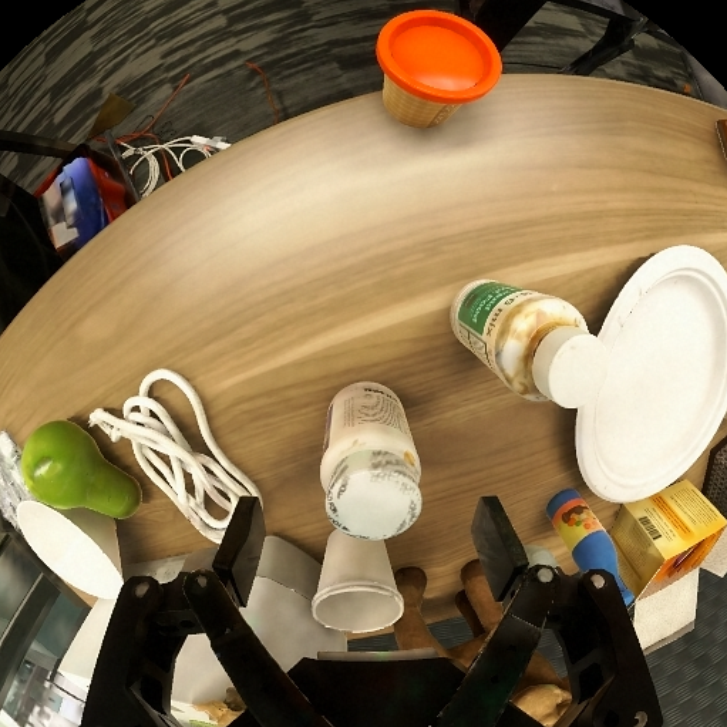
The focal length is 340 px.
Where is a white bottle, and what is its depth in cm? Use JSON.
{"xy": [367, 428], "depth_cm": 14.5}
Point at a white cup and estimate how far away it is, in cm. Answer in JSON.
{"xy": [363, 578], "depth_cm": 19.7}
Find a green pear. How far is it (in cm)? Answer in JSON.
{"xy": [70, 465], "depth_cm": 17.3}
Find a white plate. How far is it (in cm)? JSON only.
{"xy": [652, 319], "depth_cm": 17.3}
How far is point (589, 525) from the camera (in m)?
0.200
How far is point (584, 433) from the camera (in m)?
0.190
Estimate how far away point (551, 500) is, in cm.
24.2
